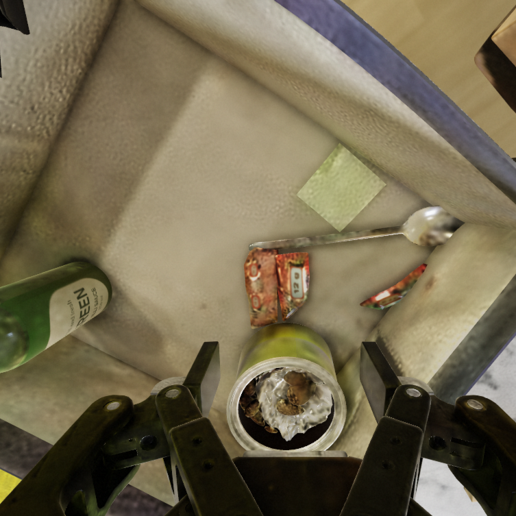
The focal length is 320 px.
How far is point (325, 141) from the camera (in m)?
0.245
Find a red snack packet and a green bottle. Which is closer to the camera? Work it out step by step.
Red snack packet: at (260, 310), depth ≈ 27.3 cm
Green bottle: at (21, 319), depth ≈ 18.2 cm
Compare the depths: 18.2 < 27.3
Closer: green bottle
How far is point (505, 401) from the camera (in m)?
0.307
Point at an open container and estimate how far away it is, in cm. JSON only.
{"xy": [281, 383], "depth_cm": 25.6}
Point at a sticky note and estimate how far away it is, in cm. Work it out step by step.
Location: (334, 181)
Opposite edges: (319, 214), (363, 163)
Size in pixels = √((363 - 319)² + (214 - 163)²) = 67 px
True size ≈ 5.1 cm
Depth = focal length × true size / size in pixels = 320 × 5.1 / 67 = 24.4 cm
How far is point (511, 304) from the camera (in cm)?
16.9
